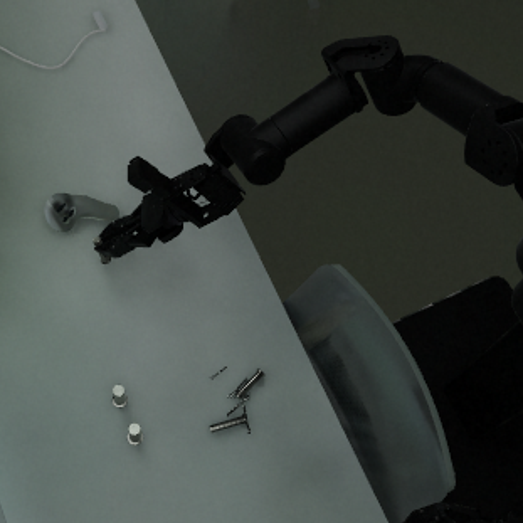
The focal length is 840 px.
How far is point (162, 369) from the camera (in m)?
1.517
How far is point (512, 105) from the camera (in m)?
1.249
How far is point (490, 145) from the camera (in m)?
1.203
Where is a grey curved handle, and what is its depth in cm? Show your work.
Location: (58, 217)
Edges: (43, 212), (119, 212)
Size in pixels = 119 - 43 = 76 px
Physical size ~ 13.5 cm
Distance = focal length * physical size / size in pixels = 840 * 13.5 / 76 = 149.2 cm
